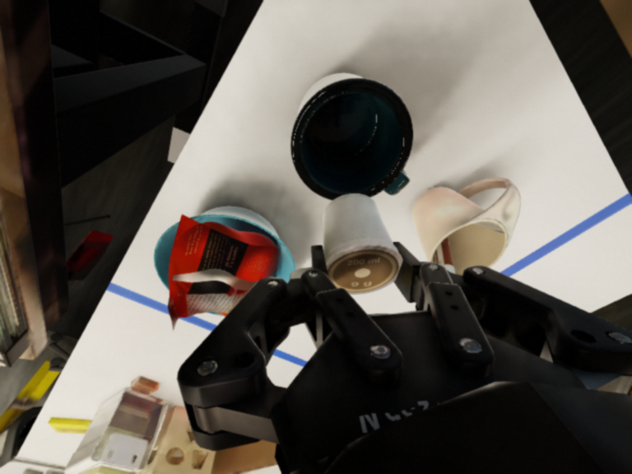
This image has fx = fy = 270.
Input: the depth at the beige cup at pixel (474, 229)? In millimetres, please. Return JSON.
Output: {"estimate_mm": 332}
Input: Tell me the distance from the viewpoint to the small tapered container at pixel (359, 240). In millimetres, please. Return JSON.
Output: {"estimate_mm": 140}
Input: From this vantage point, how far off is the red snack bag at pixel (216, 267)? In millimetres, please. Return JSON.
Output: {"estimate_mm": 299}
